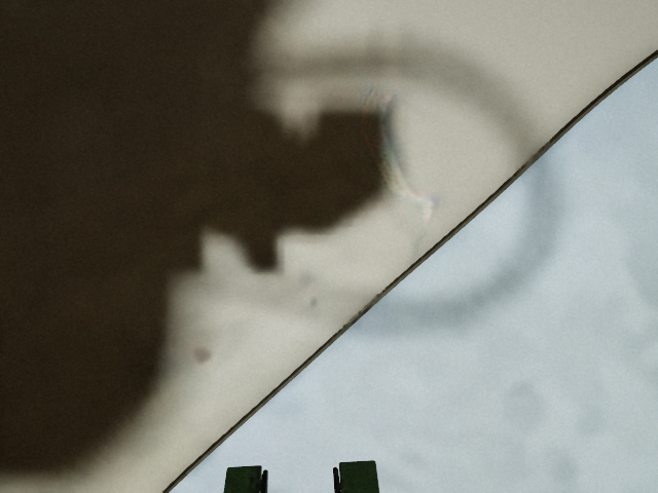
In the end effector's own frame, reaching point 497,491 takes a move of 3.0 inches to the right, 3.0 inches down and 4.4 inches forward.
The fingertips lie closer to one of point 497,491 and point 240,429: point 240,429.
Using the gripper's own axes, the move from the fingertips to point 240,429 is 0.9 inches to the left, 1.8 inches down and 4.4 inches forward.
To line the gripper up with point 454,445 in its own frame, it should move 2.3 inches to the right and 2.1 inches down.
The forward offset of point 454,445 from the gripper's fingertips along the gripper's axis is 4.4 inches.
